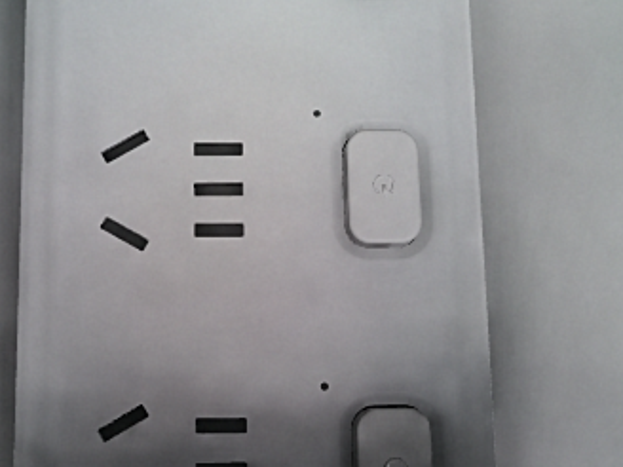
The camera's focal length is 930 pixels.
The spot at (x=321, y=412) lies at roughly 13.7 centimeters from the camera.
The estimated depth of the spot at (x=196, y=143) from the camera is 14.3 centimeters.
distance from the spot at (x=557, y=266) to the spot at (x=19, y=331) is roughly 9.6 centimeters
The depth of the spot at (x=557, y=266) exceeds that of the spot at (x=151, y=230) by 3.5 centimeters.
